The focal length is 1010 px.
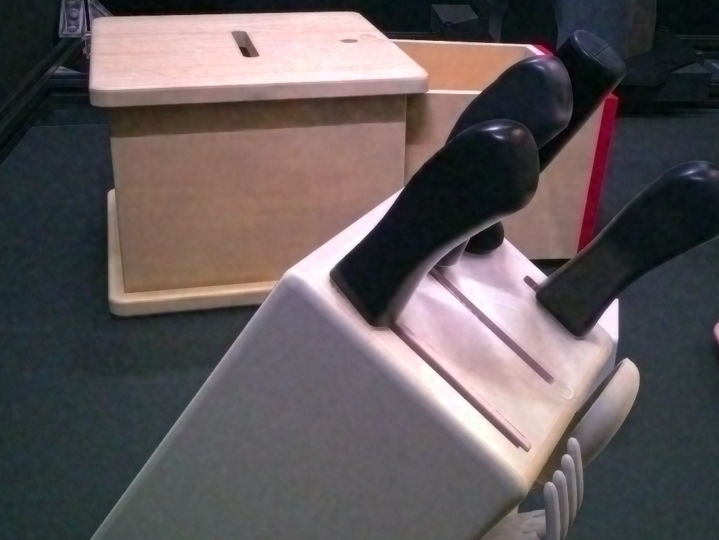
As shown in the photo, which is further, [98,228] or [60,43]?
[60,43]

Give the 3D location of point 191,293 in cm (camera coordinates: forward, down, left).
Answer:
(47.8, 1.1, 7.9)

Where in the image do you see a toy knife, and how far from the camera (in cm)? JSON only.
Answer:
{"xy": [392, 264], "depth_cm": 19.3}

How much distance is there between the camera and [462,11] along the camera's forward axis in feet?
3.18

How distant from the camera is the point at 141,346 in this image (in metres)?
0.45

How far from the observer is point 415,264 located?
0.626ft

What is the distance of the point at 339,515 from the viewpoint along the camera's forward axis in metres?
0.22

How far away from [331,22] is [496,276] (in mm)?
348

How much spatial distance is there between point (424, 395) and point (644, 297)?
332 mm

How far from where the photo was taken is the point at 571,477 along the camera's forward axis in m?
0.20

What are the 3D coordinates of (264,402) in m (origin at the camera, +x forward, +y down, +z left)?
(0.217, 0.028, 0.020)

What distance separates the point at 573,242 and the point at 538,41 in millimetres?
308

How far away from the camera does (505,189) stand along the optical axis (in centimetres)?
17.5

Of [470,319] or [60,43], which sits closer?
[470,319]

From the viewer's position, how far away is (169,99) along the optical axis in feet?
1.42

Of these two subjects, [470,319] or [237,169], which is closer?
[470,319]

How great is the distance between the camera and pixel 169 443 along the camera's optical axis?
9.25 inches

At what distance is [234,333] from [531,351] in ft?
0.84
